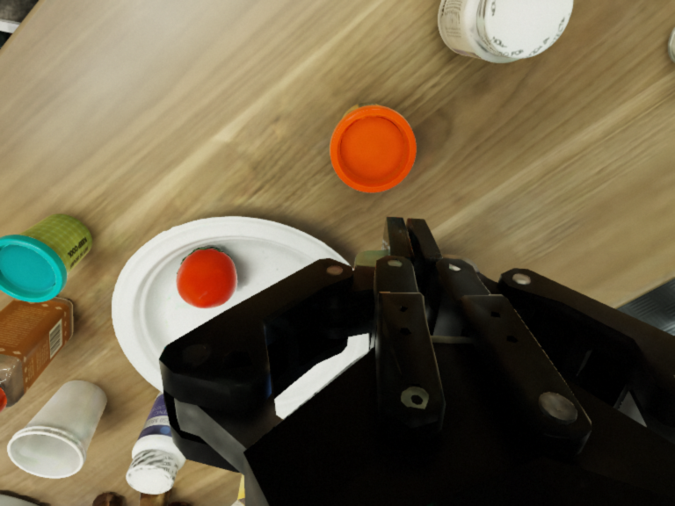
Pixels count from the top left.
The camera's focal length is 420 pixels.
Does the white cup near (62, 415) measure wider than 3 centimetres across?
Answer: Yes
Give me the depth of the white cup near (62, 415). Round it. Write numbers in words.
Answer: Thirty-seven centimetres
